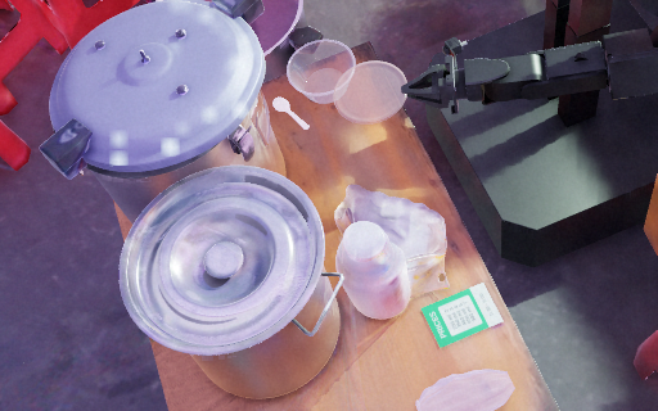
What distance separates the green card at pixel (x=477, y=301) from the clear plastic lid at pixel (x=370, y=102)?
0.42m

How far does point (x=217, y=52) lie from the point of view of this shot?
1.40m

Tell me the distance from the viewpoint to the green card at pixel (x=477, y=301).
1.56m

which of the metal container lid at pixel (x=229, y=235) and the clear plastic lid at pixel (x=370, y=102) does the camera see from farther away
The clear plastic lid

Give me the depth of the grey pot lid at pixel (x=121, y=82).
1.39m

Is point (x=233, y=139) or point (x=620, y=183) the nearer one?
Point (x=233, y=139)

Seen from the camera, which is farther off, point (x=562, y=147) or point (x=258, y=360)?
Point (x=562, y=147)

